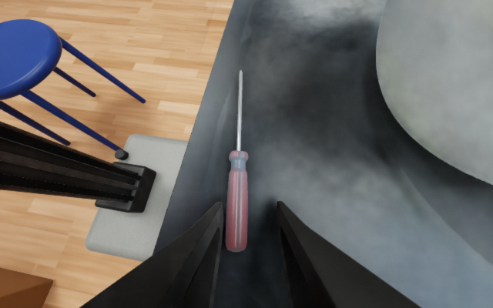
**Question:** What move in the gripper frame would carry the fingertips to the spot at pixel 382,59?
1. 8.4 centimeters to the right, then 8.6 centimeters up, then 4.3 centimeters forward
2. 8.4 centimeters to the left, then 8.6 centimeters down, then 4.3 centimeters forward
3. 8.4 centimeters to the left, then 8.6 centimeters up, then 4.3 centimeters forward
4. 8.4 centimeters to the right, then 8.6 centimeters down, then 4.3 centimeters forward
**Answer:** 1. 8.4 centimeters to the right, then 8.6 centimeters up, then 4.3 centimeters forward

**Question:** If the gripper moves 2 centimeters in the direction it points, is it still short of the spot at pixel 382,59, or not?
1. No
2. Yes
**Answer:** 2. Yes

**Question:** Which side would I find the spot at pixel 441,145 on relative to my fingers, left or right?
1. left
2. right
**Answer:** 2. right

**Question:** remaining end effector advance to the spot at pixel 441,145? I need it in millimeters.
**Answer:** 10 millimeters

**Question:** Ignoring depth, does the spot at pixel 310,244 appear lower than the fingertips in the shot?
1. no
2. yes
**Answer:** 2. yes

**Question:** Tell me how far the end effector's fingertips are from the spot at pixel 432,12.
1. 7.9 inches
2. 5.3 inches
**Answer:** 2. 5.3 inches

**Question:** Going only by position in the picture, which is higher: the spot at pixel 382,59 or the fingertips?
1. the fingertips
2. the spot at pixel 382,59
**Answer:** 2. the spot at pixel 382,59

